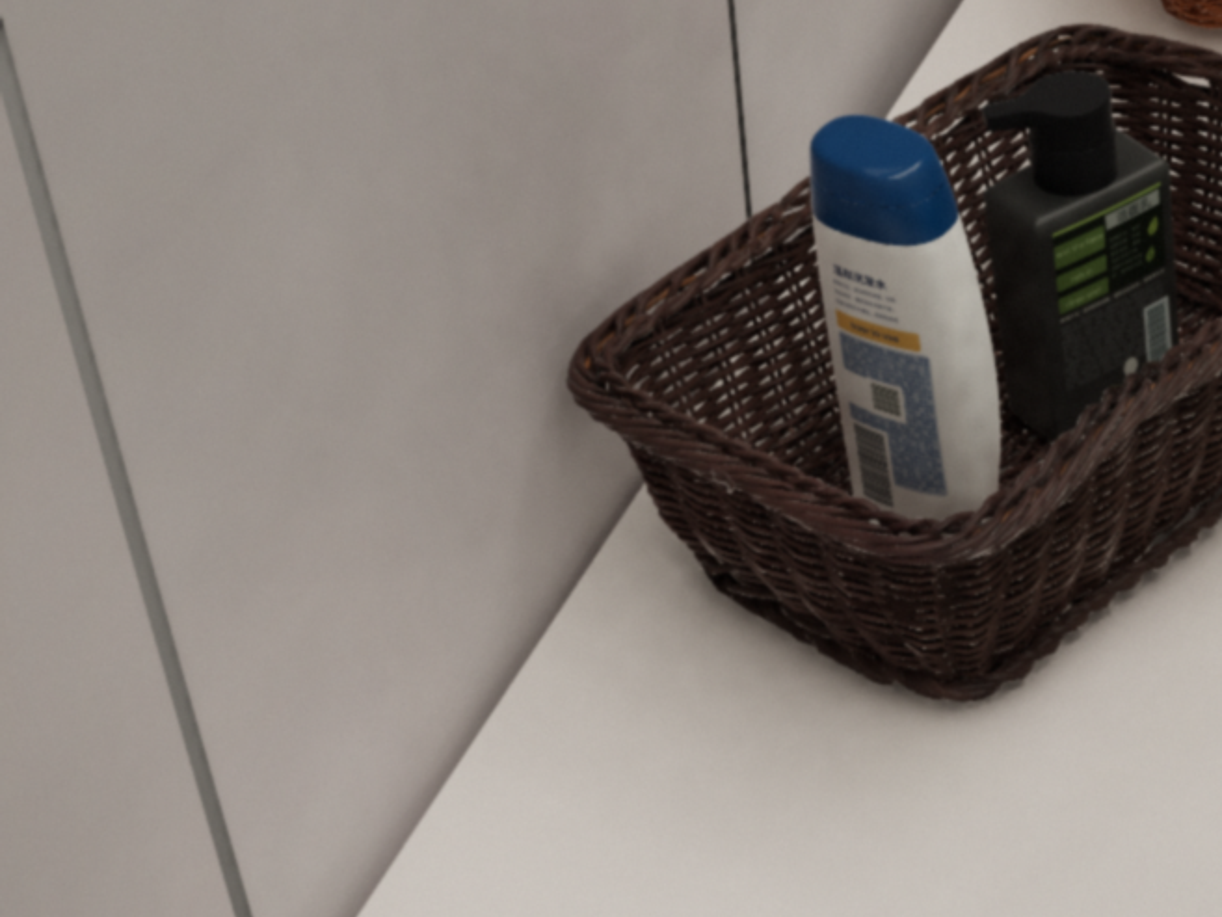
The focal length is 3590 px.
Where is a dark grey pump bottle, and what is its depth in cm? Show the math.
Pixel: (1049, 248)
Endpoints: (991, 261), (1173, 247)
Span in pixels = √((1173 - 991)² + (261 - 247)²) = 183 px
True span ≈ 6.8 cm
Distance = focal length · true span / span in pixels = 3590 · 6.8 / 183 = 133.4 cm
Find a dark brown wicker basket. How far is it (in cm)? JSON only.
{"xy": [824, 581], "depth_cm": 123.8}
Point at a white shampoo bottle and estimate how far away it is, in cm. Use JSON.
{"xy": [938, 328], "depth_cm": 123.1}
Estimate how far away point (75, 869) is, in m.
1.033
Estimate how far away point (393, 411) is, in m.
1.167
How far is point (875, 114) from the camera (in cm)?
158.1
